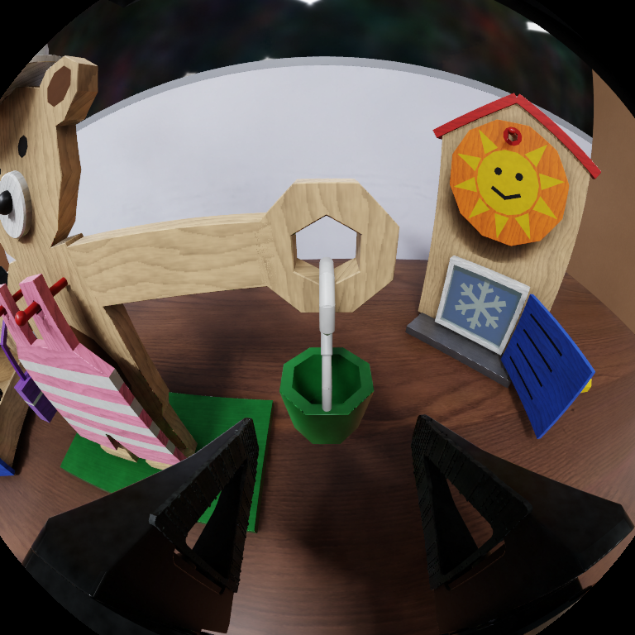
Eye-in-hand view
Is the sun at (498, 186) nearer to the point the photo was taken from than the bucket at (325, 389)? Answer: No
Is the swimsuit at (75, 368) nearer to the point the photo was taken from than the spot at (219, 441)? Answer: No
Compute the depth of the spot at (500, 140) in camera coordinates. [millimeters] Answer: I'd estimate 152 mm.
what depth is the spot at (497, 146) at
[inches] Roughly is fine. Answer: Maybe 6 in.
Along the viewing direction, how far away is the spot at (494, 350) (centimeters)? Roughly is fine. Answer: About 25 cm.
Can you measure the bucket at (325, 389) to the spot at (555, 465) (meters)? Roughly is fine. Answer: 0.24 m or so.
